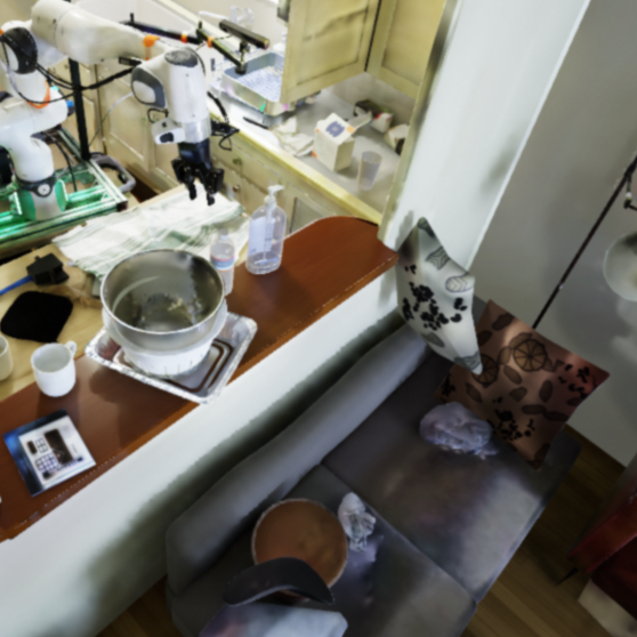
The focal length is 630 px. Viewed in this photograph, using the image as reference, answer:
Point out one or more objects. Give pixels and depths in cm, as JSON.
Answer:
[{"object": "clear pump bottle", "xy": [264, 236], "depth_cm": 162.2}, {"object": "white mug", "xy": [3, 363], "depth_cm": 151.8}, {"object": "cream cabinet door", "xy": [319, 18], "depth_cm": 192.1}, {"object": "steel bowl", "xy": [179, 287], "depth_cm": 146.7}, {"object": "black pot holder", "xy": [33, 307], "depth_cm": 171.8}]

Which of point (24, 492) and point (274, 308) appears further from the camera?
point (274, 308)

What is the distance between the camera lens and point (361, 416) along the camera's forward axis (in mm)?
2145

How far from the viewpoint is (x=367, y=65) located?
7.371ft

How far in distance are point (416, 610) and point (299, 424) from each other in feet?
2.020

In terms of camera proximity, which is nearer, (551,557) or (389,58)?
(389,58)

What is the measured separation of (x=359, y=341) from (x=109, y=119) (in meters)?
1.870

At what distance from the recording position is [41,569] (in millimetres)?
1498

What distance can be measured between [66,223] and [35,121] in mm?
373

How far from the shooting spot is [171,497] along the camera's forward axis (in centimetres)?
183.5

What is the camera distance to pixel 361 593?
1.819m

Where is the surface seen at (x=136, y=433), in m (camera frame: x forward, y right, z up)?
(1.349, -0.389, -0.245)

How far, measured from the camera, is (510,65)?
1816 millimetres

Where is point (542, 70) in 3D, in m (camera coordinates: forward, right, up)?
(2.038, 0.726, 0.804)

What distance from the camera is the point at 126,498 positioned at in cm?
161.2

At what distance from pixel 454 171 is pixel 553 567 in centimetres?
156.2

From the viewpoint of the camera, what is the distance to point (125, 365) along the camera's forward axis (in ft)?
4.782

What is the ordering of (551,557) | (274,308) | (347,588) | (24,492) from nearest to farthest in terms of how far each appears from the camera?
(24,492) < (274,308) < (347,588) < (551,557)
